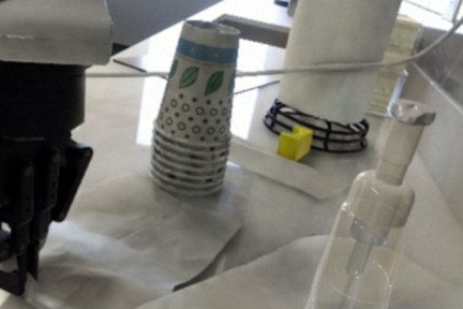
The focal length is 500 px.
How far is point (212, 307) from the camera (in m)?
0.352
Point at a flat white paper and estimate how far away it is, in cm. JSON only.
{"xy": [245, 149], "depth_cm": 66.8}
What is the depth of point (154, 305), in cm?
33.7
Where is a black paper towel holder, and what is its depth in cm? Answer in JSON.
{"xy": [273, 117], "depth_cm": 77.3}
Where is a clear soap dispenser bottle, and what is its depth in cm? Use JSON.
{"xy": [339, 290], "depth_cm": 31.9}
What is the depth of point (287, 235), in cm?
50.3
